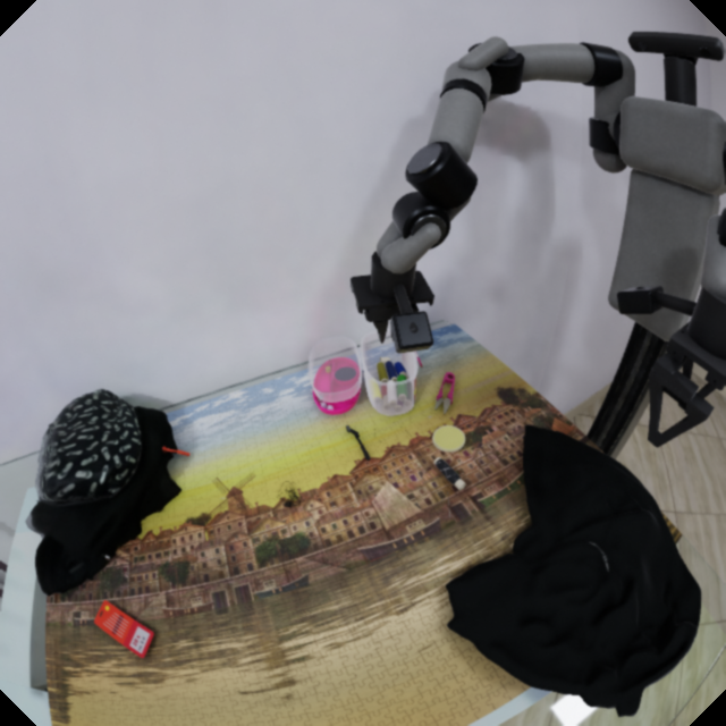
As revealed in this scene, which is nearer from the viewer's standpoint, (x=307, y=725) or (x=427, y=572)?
(x=307, y=725)

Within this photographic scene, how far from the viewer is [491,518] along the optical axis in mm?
351

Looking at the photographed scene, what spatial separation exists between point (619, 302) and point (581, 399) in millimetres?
1370

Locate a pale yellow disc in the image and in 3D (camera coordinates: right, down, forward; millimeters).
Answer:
(449, 437), at (122, 105, 456)

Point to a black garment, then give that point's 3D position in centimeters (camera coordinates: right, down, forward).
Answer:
(64,545), at (-40.7, 24.8, 27.9)

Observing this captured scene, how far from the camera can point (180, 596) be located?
28.7cm

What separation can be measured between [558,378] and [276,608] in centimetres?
120.3

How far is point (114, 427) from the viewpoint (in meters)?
0.350

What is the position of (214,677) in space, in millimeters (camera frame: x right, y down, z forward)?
(-151, 322, 212)

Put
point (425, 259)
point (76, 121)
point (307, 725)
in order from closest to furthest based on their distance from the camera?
point (307, 725) → point (76, 121) → point (425, 259)

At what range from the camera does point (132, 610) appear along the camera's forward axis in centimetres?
25.9

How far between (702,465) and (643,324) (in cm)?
138.9

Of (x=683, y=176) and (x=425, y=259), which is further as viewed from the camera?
(x=425, y=259)

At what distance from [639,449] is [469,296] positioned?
1.282 meters

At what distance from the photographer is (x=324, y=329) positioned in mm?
624

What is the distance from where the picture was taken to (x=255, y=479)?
1.405 feet

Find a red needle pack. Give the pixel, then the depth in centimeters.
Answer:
[119,625], 23.5 centimeters

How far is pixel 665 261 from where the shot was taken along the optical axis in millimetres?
385

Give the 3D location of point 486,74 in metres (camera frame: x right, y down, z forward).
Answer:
(0.173, -0.406, 0.327)

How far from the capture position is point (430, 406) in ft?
1.690
